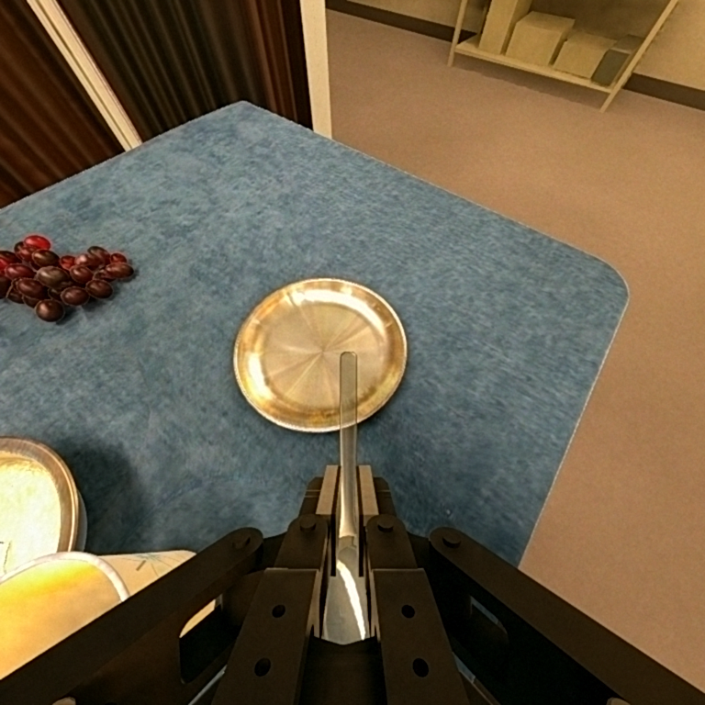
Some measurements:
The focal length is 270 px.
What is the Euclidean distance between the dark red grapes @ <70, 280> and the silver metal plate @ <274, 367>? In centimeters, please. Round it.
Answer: 20 centimetres
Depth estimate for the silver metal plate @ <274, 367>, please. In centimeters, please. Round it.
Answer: 23 centimetres
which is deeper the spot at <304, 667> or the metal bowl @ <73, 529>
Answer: the metal bowl @ <73, 529>
